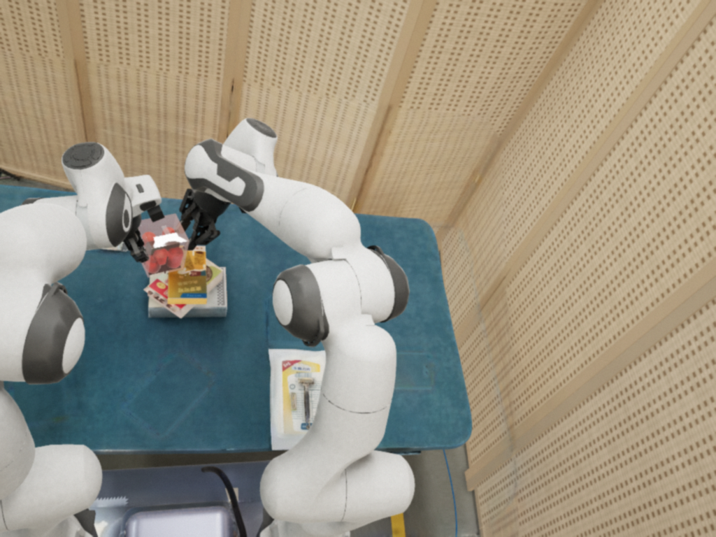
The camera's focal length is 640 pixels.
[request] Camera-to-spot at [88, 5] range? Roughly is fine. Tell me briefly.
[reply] 1.9 m, roughly.
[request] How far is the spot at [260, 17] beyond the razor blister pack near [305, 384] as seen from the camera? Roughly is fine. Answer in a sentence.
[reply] The spot at [260, 17] sits 0.4 m further back.
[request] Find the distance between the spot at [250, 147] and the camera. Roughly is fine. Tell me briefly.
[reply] 1.3 m, roughly.
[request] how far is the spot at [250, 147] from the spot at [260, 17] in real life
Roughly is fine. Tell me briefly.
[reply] 0.9 m
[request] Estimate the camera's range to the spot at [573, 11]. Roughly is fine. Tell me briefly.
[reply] Looks like 1.9 m.
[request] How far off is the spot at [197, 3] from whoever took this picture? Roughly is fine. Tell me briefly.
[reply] Approximately 1.9 m.
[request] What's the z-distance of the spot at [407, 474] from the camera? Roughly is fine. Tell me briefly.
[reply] 1.1 m from the camera.
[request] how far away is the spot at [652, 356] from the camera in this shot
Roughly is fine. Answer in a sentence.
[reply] That's 1.4 m.
